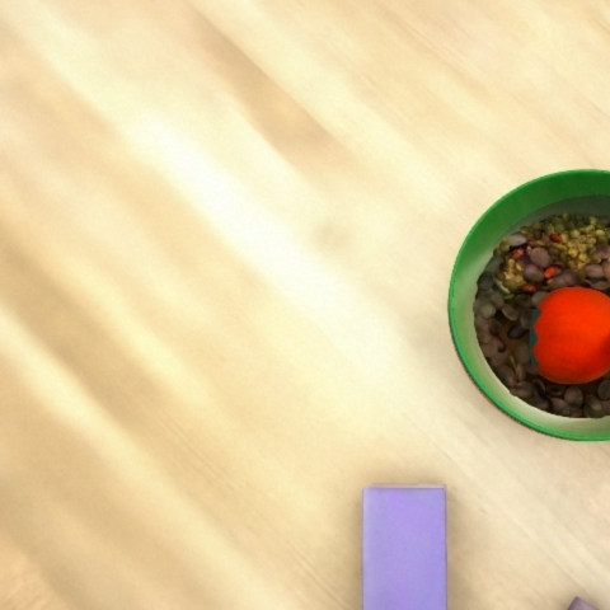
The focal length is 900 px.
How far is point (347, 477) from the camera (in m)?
0.449
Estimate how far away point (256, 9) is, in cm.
49.1
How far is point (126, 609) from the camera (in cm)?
44.7
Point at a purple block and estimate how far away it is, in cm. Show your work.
Location: (417, 545)
Edges: (362, 546), (447, 546)
Apparent size = 447 - 362 = 85 px
Physical size: about 3.8 cm
Depth = focal length * physical size / apparent size = 900 * 3.8 / 85 = 40.2 cm
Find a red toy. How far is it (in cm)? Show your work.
Location: (568, 352)
Edges: (540, 300), (609, 369)
Apparent size = sqrt((609 - 540)^2 + (369 - 300)^2) = 98 px
Physical size: about 4.3 cm
Depth = focal length * physical size / apparent size = 900 * 4.3 / 98 = 39.5 cm
